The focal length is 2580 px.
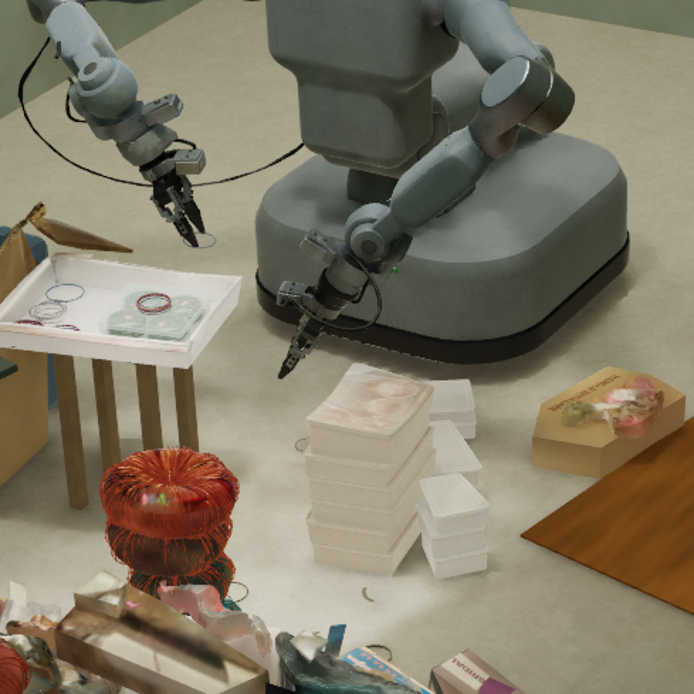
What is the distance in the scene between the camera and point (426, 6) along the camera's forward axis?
13.887 ft

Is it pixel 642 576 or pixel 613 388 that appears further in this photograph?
pixel 613 388

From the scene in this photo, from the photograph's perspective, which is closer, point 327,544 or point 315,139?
point 327,544

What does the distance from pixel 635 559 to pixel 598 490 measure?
0.215 metres

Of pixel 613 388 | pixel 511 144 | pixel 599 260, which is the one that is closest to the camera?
pixel 511 144

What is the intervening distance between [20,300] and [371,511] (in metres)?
0.668

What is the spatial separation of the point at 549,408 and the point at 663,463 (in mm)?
217

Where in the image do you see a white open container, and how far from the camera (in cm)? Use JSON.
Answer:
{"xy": [104, 290], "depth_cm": 423.0}

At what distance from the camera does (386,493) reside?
3978 mm

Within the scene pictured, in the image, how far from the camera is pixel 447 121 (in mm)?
4523

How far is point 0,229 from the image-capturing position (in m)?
4.408

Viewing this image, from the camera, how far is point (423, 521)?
13.245ft

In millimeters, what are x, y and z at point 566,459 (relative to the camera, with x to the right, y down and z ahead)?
(367, 187, 4288)

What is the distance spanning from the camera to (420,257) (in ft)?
14.752

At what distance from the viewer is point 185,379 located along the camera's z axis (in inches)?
164.49

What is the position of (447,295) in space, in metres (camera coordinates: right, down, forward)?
(0.176, -0.089, 4.492)

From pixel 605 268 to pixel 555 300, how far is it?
0.626 ft

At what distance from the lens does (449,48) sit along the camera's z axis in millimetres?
4358
